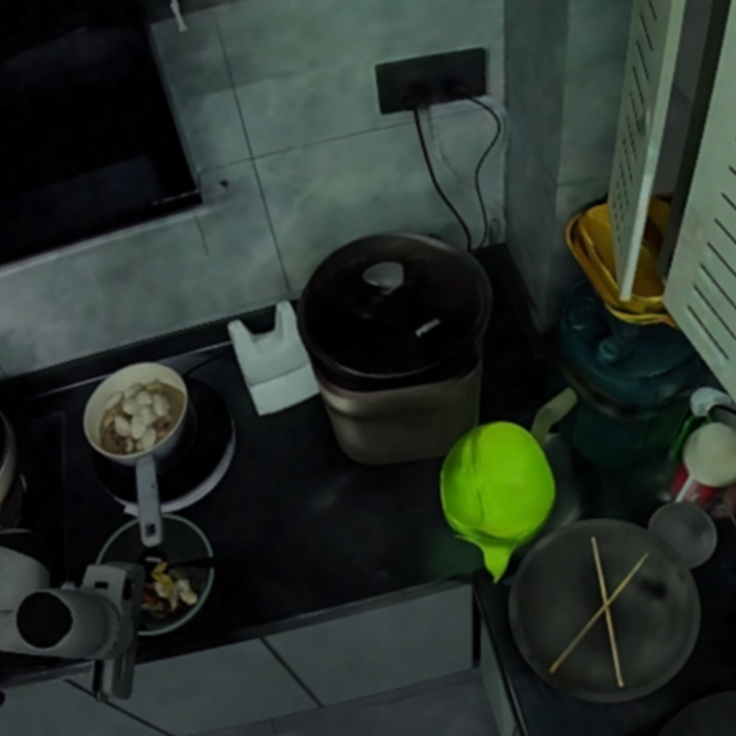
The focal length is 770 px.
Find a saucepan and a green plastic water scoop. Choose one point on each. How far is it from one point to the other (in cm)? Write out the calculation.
Saucepan: pixel (184, 413), depth: about 121.4 cm
Green plastic water scoop: pixel (486, 486), depth: about 127.6 cm
Gap across the image: about 50.5 cm
Depth gap = 127.6 - 121.4 = 6.2 cm
Distance = sqrt(gap across the image^2 + depth gap^2) = sqrt(50.5^2 + 6.2^2) = 50.9 cm
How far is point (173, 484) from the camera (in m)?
1.246
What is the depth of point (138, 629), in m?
1.050
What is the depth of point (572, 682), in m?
1.071
